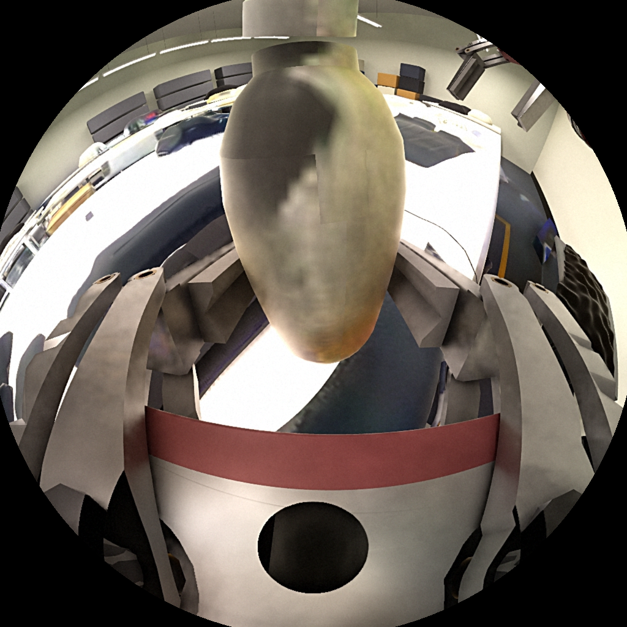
### Guess how far the spot at pixel (x=179, y=233) is from the lens.
[A] 47 cm [B] 167 cm [C] 25 cm [D] 89 cm
C

### At what distance from the camera does the cream container @ (x=298, y=183) appear?
[A] 4 cm [B] 2 cm
A

### Please compare the spot at pixel (x=439, y=235) and the spot at pixel (x=503, y=253) and say which is nearer to the camera.
[A] the spot at pixel (x=503, y=253) [B] the spot at pixel (x=439, y=235)
B

### Which is closer to where the photo was taken from, the spot at pixel (x=345, y=393) or the spot at pixel (x=455, y=140)?
[A] the spot at pixel (x=345, y=393) [B] the spot at pixel (x=455, y=140)
A

### How do the spot at pixel (x=203, y=120) and the spot at pixel (x=318, y=411) compare, which is closer to the camera?
[A] the spot at pixel (x=318, y=411) [B] the spot at pixel (x=203, y=120)
A

